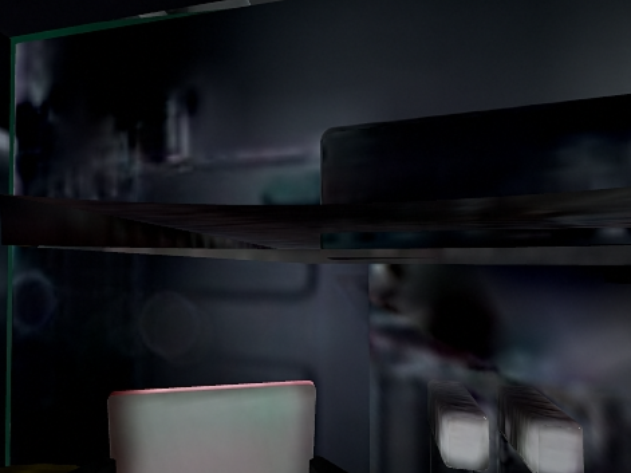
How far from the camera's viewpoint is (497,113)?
32mm

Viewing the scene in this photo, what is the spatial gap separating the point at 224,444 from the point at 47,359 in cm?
7.7

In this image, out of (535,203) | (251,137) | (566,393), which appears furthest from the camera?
(251,137)

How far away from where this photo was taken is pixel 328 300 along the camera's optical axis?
109mm

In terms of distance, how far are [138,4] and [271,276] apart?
3.22 inches

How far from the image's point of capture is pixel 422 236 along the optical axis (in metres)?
0.032

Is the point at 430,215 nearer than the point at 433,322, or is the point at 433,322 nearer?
the point at 430,215

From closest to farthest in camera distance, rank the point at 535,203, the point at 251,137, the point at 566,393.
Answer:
the point at 535,203
the point at 566,393
the point at 251,137

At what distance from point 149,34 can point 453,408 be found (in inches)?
4.65

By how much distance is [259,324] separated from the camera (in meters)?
0.111

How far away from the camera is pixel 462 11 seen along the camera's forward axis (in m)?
0.109

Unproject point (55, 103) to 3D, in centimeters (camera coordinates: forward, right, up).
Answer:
(12.3, -7.8, 4.0)

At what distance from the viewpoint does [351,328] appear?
10.8cm

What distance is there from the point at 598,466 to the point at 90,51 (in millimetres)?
156

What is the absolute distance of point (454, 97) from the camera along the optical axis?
0.108 metres

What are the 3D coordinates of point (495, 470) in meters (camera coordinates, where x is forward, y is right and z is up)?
(0.091, 0.034, -0.046)

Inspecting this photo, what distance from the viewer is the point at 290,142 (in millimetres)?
113

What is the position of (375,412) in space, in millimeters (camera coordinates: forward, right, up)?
(94, 12, -37)

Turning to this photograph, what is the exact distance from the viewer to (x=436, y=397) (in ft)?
0.268

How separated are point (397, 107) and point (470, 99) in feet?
0.052

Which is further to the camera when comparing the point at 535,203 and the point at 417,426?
the point at 417,426

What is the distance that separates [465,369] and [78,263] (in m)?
0.103
